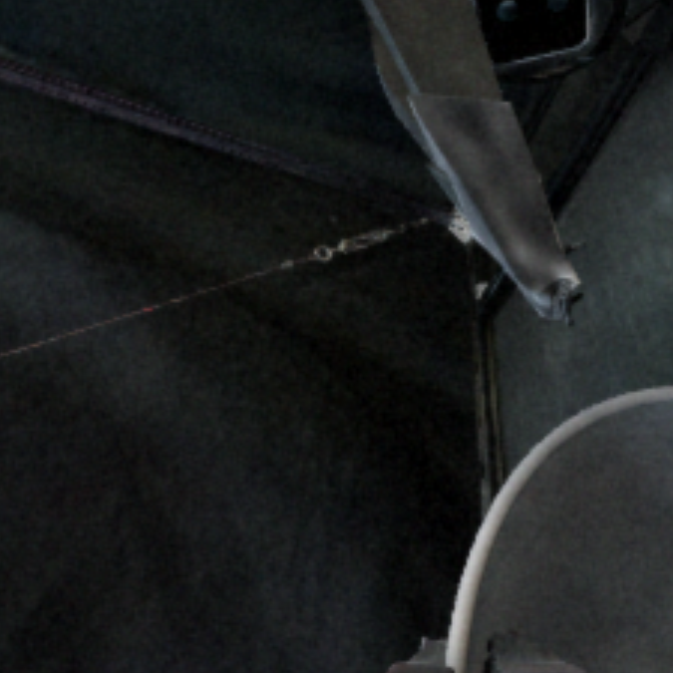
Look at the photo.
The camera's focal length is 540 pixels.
Of the surface at 85,471 and the surface at 243,34, the camera is closer to the surface at 85,471.
The actual distance between the surface at 186,100 and the surface at 160,216 is close to 168 mm.
The depth offset of the surface at 186,100 relative to the surface at 154,402 is 175 mm.
Between the surface at 243,34 and the surface at 602,267, the distance is 472 mm.
The surface at 602,267 sits 373 mm from the camera.
